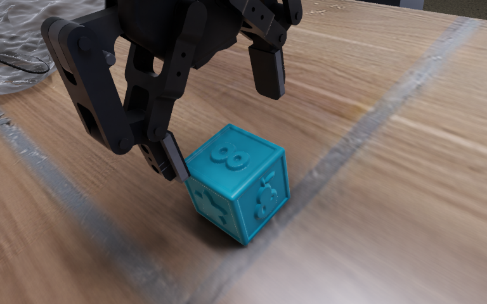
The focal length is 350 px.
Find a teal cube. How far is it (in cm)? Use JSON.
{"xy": [235, 164], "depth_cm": 22.9}
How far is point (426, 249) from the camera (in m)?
0.23
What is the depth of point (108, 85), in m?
0.14
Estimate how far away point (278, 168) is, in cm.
23.9
